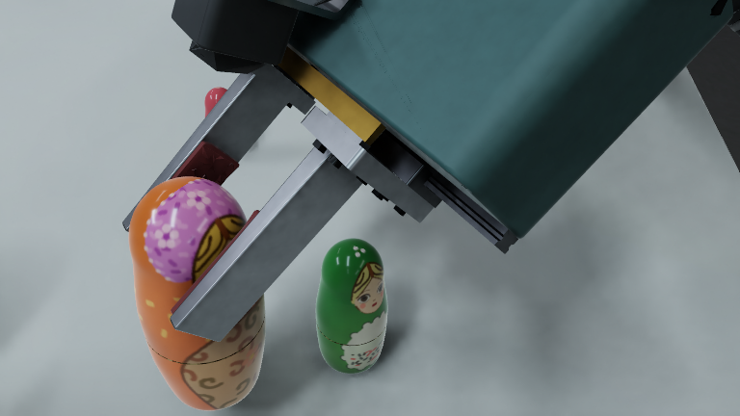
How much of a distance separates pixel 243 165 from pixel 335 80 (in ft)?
0.837

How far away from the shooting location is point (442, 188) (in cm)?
16.0

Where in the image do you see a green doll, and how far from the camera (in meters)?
(356, 266), 0.237 meters

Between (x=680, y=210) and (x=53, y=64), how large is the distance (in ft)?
1.609

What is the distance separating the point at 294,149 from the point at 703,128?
12.13 inches

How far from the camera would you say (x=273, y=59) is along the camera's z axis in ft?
0.517

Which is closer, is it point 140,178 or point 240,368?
point 240,368

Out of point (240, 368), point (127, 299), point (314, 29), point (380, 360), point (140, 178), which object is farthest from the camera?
point (140, 178)

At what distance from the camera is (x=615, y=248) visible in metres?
0.347

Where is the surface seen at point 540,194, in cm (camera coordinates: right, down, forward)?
(4.0, -0.3, 14.3)

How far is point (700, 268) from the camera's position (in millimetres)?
336

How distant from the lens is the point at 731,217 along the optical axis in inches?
14.70

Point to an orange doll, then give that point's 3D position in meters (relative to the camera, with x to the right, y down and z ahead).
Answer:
(218, 393), at (-0.053, 0.065, 0.212)

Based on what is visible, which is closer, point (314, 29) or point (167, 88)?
point (314, 29)

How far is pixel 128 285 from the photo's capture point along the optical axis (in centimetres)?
31.1

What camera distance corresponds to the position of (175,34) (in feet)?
1.839

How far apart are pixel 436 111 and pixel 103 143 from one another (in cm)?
34.4

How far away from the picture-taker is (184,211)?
17.3 centimetres

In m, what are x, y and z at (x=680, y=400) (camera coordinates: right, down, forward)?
(0.138, 0.085, 0.269)
